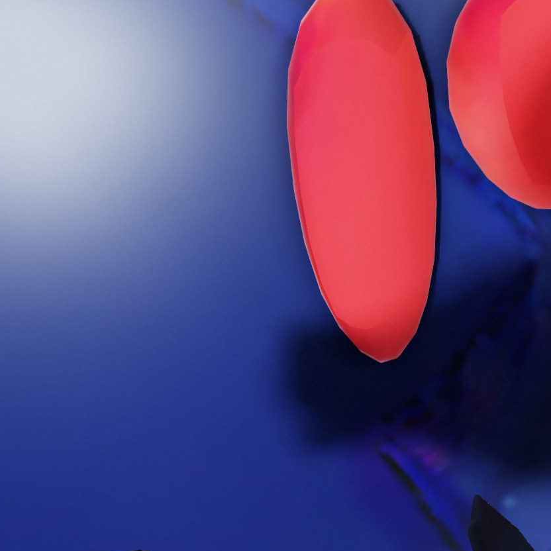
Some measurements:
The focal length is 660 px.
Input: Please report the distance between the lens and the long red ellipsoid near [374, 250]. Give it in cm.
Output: about 18.2 cm
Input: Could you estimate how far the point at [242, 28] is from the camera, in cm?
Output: about 19.1 cm
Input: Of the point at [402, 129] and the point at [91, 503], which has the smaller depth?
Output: the point at [402, 129]
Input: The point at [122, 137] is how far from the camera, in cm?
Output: about 19.8 cm
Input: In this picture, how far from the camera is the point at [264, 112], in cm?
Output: about 19.7 cm
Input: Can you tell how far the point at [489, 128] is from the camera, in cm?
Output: about 17.9 cm
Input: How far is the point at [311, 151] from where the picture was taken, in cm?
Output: about 17.4 cm
